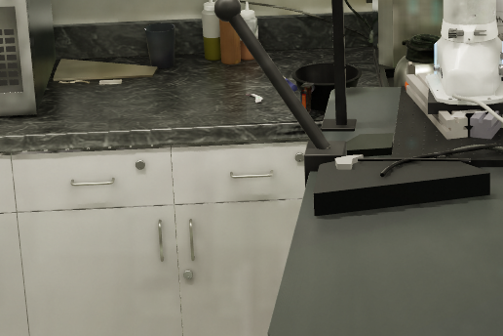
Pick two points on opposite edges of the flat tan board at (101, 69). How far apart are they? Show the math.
Actual span: about 28.5 cm
Edges: (56, 69), (157, 69)
Apparent span = 157 - 56 = 101 px
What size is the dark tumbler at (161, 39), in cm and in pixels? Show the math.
Actual span: about 13.3 cm
Edges: (159, 23), (166, 68)
Apparent span = sqrt((166 - 159)^2 + (68 - 23)^2) = 46 px
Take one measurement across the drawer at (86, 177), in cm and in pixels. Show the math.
Actual span: about 39.7 cm
Edges: (13, 181), (172, 174)
Apparent span = sqrt((172 - 13)^2 + (181 - 174)^2) = 159 px
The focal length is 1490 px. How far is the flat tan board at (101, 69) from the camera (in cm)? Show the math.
Depth = focal length * actual span / apparent span = 1490 * 28.5 / 101 = 420.4 cm
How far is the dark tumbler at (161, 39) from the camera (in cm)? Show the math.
Depth = focal length * actual span / apparent span = 1490 * 13.3 / 46 = 430.8 cm
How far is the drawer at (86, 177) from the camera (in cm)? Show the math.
Depth = focal length * actual span / apparent span = 1490 * 39.7 / 159 = 372.0 cm
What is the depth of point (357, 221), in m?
2.693
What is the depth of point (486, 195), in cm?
277.8
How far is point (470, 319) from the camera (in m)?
2.319
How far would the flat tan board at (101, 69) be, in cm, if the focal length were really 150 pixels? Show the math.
Depth = focal length * actual span / apparent span = 150 * 28.5 / 101 = 42.3 cm
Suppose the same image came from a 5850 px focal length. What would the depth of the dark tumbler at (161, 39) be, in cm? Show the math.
Depth = focal length * actual span / apparent span = 5850 * 13.3 / 46 = 1691.4 cm
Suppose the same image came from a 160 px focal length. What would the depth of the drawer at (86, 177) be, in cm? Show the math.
Depth = focal length * actual span / apparent span = 160 * 39.7 / 159 = 39.9 cm
